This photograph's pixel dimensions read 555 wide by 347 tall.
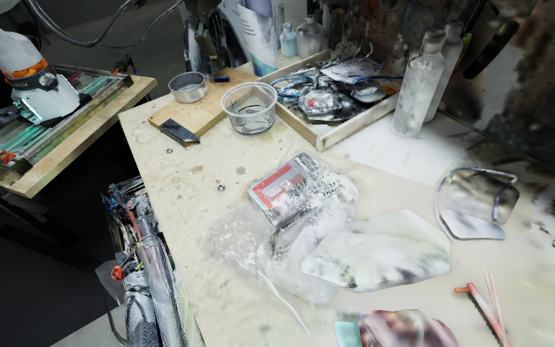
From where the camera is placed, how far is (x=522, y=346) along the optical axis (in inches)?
11.78

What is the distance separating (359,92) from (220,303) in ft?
1.505

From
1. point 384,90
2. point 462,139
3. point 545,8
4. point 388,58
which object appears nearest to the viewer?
point 545,8

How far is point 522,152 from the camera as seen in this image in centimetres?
48.4

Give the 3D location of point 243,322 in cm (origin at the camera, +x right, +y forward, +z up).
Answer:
(-4.4, 34.1, -19.0)

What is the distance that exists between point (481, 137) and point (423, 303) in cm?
34.4

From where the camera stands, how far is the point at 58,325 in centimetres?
122.1

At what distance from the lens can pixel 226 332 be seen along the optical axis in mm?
336

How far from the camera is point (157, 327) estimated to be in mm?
536

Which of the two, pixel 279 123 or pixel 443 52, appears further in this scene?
pixel 279 123

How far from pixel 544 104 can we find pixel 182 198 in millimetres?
568

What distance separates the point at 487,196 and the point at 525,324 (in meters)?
0.179

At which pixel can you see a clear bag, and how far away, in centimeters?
(273, 254), 37.6 centimeters

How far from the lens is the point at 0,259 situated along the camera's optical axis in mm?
1466

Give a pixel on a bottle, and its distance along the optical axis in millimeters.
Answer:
(416, 100), 455 millimeters

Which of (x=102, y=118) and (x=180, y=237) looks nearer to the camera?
(x=180, y=237)

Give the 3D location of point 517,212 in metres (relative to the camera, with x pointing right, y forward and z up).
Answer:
(0.358, 0.400, -0.059)

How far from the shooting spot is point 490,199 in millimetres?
413

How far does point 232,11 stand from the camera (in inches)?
46.51

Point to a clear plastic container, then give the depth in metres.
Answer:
(251,124), 0.536 metres
